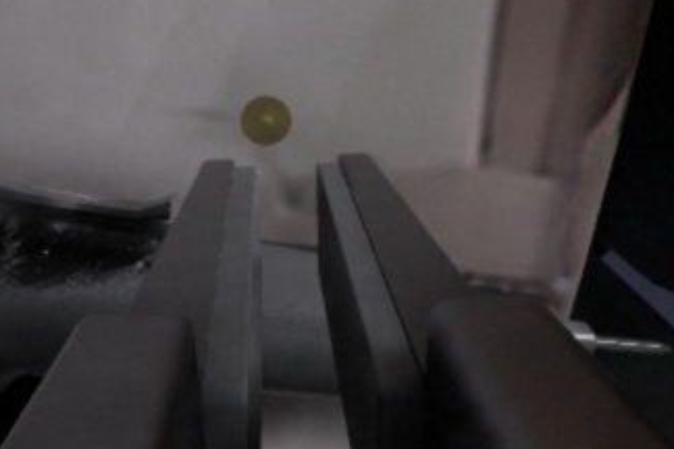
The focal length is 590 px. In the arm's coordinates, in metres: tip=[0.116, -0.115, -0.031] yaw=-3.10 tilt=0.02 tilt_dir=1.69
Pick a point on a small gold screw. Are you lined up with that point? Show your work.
Small gold screw: at (269, 127)
Going straight down, the gripper lands at: (278, 119)
Error right in the picture ≈ -0.002 m
Error up in the picture ≈ -0.001 m
Picture right, in the arm's axes = (cos(yaw), sin(yaw)) = (cos(-3.10), sin(-3.10)) = (-0.999, -0.042)
Picture up, in the arm's axes = (-sin(yaw), cos(yaw)) = (0.042, -0.999)
Move = error right × picture right + error up × picture up = -0.002 × (-0.999, -0.042) + (-0.001) × (0.042, -0.999) = (0.002, 0.001) m
New position = tip + move = (0.116, -0.115) + (0.002, 0.001) = (0.118, -0.114) m
Length of the move = √(0.002² + 0.001²) = 0.002 m
Lined up (within 0.02 m)? 0.002 < 0.02, so yes
